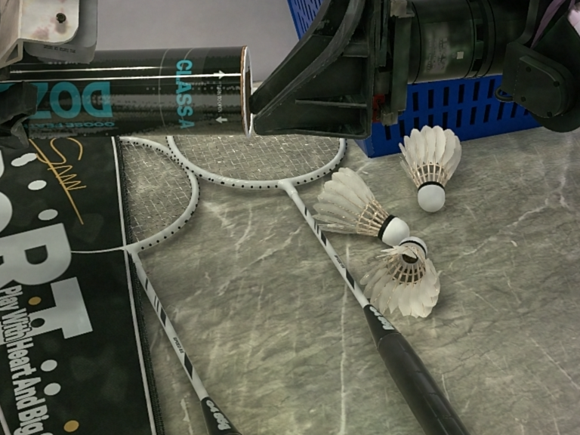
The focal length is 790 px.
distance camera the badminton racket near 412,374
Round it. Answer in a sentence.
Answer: I'd say 58 cm.
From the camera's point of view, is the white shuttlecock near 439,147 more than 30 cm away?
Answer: Yes.
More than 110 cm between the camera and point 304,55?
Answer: No.
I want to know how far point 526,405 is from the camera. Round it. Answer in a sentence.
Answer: It's about 58 cm away.
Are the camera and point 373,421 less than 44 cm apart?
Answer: No.
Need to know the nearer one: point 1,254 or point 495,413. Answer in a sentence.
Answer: Point 495,413 is in front.
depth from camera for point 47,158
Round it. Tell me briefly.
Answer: 89 cm.
